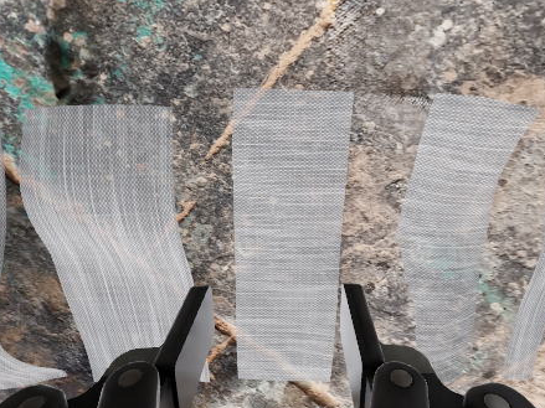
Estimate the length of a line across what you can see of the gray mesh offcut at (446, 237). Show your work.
Actual size ≈ 23.0 cm
Endpoints: (415, 343), (488, 98)
Apparent size = √((488 - 415)² + (343 - 98)²) = 256 px
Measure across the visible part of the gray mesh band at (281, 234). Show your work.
Actual size ≈ 9.9 cm
Endpoints: (234, 233), (341, 237)
Apparent size = √((341 - 234)² + (237 - 233)²) = 107 px
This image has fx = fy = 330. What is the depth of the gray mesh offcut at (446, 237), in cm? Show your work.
Depth = focal length × actual size / apparent size = 330 × 23.0 / 256 = 29.6 cm
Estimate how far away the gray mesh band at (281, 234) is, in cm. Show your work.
Depth = focal length × actual size / apparent size = 330 × 9.9 / 107 = 30.5 cm
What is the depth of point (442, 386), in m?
0.080
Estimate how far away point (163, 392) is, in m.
0.080
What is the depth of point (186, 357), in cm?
9.3
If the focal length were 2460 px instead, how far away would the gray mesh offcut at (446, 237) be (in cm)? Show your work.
Depth = focal length × actual size / apparent size = 2460 × 23.0 / 256 = 221.0 cm
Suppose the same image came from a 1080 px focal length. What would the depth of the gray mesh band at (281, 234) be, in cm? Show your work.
Depth = focal length × actual size / apparent size = 1080 × 9.9 / 107 = 99.9 cm
